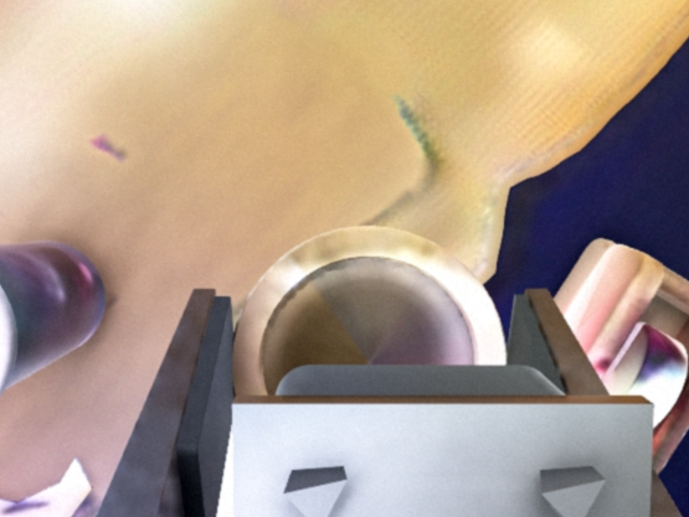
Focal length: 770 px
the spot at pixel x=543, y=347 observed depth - 12.8 cm
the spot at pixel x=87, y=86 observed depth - 36.6 cm
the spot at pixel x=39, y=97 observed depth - 36.6 cm
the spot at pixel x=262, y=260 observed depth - 37.5 cm
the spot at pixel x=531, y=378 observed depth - 6.2 cm
